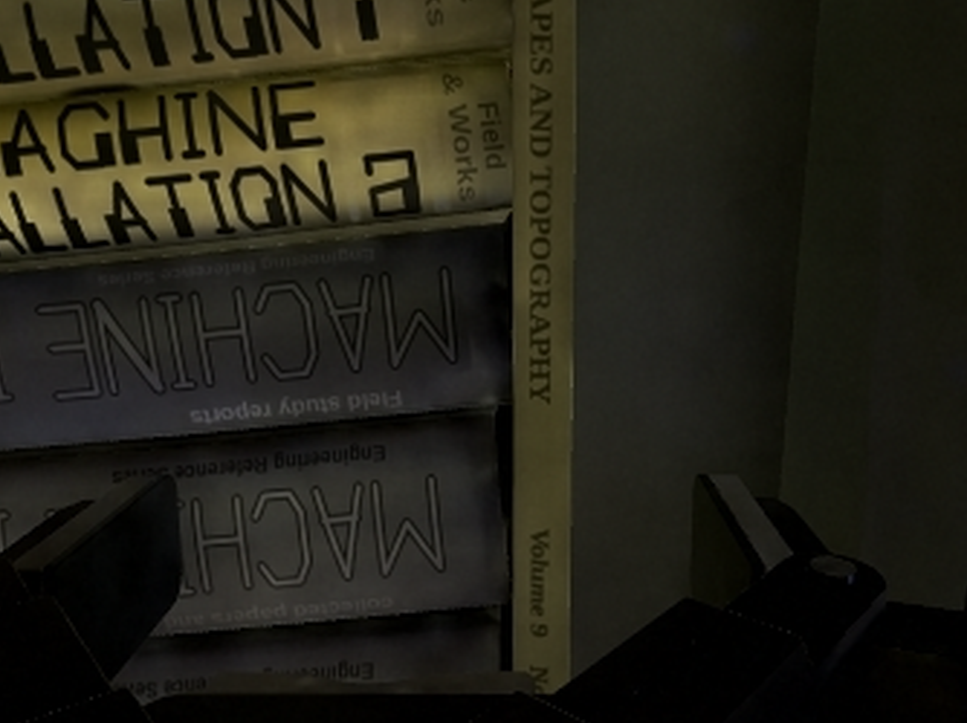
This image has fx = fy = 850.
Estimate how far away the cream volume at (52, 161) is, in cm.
15.7
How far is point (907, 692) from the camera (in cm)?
9.1
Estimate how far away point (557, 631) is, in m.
0.13
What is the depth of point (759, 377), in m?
0.33
